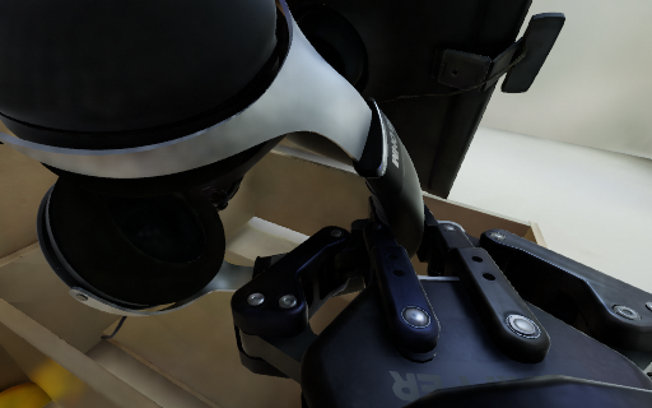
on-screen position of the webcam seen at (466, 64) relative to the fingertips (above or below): Above.
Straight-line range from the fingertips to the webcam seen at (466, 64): 23.2 cm.
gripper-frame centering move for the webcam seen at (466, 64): Right by 10.2 cm, up by 8.8 cm.
